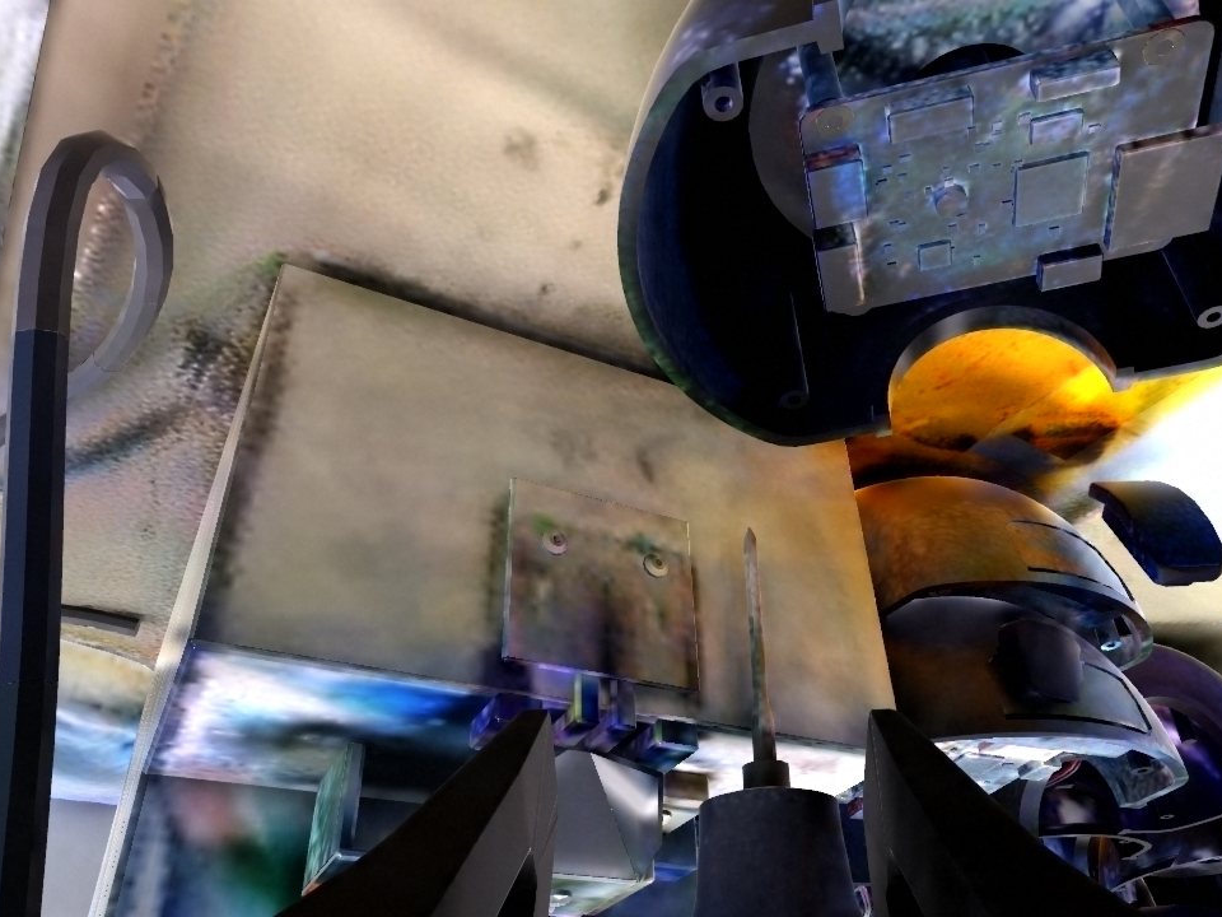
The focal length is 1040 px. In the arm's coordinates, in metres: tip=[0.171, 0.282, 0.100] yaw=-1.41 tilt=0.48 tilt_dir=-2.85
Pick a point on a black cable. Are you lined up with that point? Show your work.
Black cable: at (47, 298)
Spot straight below the gripper: (671, 261)
Error right in the image: about -0.065 m
Error up in the image: about 0.036 m (measured in the arm's xy plane; from this camera angle, the point appears below the landing spot)
Image right, in the arm's axes = (cos(yaw), sin(yaw)) = (cos(-1.41), sin(-1.41)) = (0.160, -0.987)
Image up, in the arm's axes = (-sin(yaw), cos(yaw)) = (0.987, 0.160)
Move = error right * image right + error up * image up = -0.065 * (0.160, -0.987) + 0.036 * (0.987, 0.160) = (0.025, 0.070) m
Goal = tip + move = (0.171, 0.282) + (0.025, 0.070) = (0.196, 0.352) m
Distance to move = sqrt(0.025^2 + 0.070^2) = 0.074 m
Lined up (within 0.02 m)? 0.074 >= 0.02, so no
